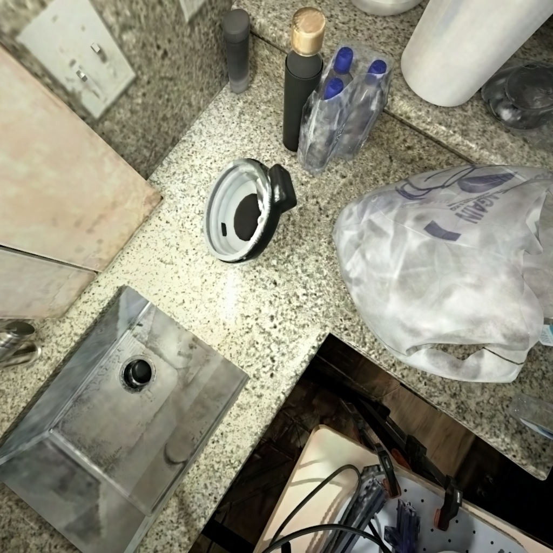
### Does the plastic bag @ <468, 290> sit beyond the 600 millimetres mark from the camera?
No.

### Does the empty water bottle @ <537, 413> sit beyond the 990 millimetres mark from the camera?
No.

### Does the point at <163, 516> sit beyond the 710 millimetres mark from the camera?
No.

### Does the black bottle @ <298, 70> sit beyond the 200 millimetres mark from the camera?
Yes.

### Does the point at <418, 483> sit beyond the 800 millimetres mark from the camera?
No.

